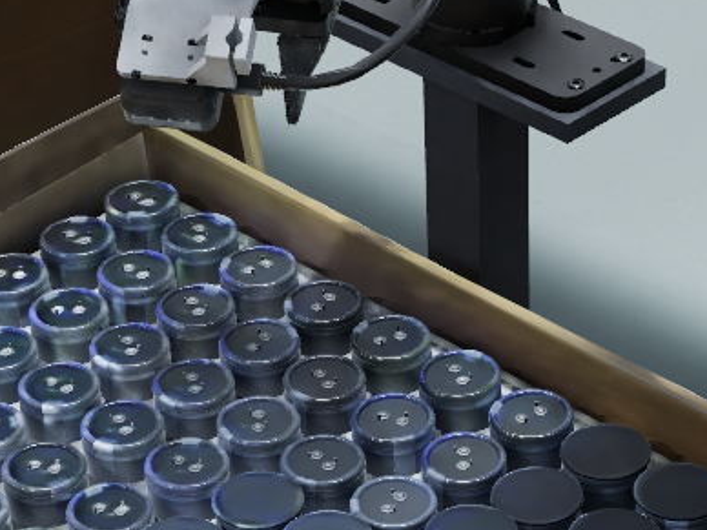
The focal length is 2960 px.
What's the range from the camera to the surface at (594, 263)? Report lengths in meters. -> 2.14
Okay, the surface at (594, 192) versus the surface at (527, 501): which one's closer to the camera? -> surface at (527, 501)
Give an estimate of the distance between the surface at (527, 501) and the surface at (594, 192). Report lengths in meters. -> 0.95
Measure the straight-line distance from the surface at (194, 509) to the surface at (594, 263). Report lengths in meters. -> 0.88
Would the surface at (669, 71) be farther from the viewpoint than the surface at (11, 399)? Return a boolean. -> True
does the surface at (194, 509) exceed 3.2 m in distance from the camera
Return a boolean. -> False
Find the depth of the surface at (556, 458). Report lengths in meters. -> 1.33
